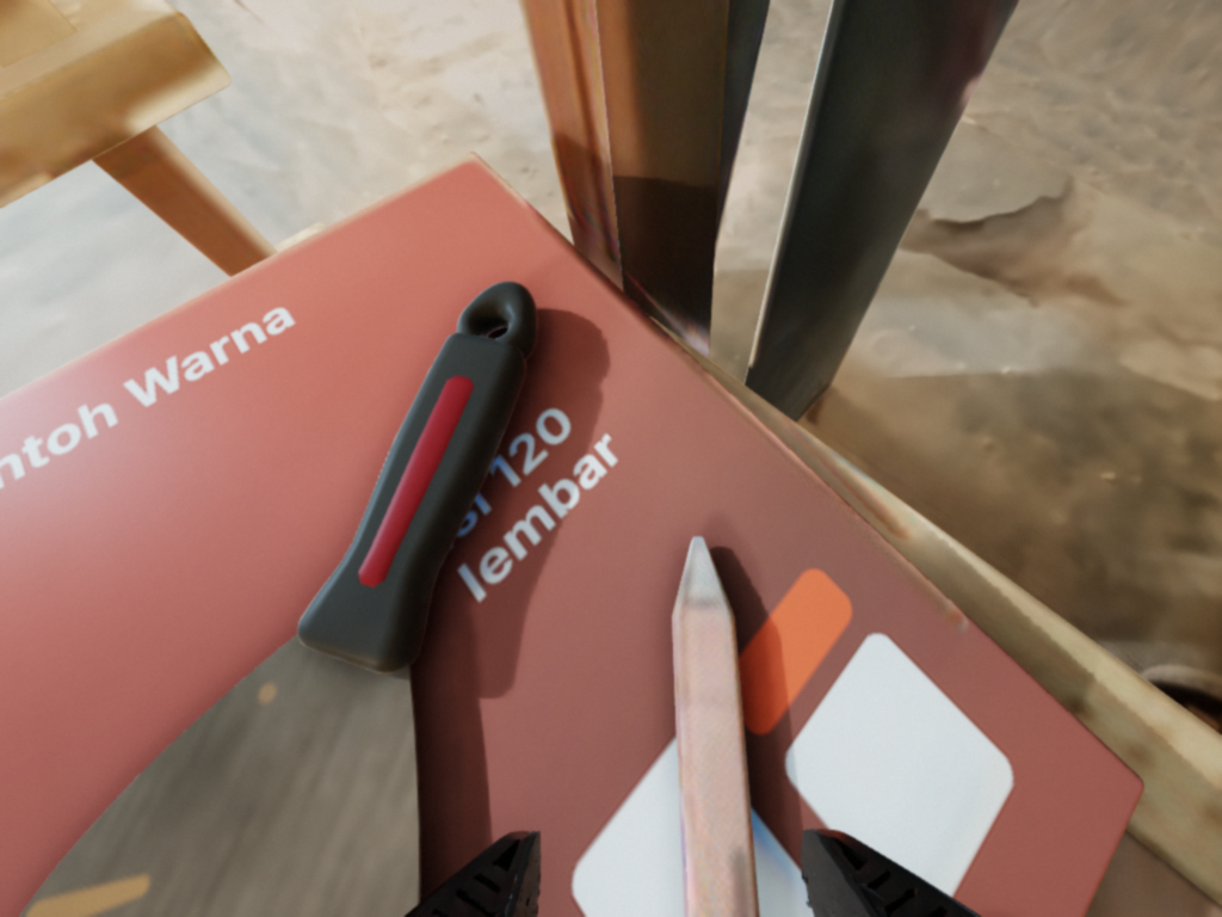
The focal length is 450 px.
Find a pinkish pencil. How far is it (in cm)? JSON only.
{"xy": [722, 887], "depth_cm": 10.0}
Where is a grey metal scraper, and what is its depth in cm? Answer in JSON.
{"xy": [316, 732], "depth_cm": 11.3}
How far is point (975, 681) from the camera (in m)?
0.12
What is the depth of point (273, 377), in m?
0.16
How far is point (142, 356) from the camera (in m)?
0.17
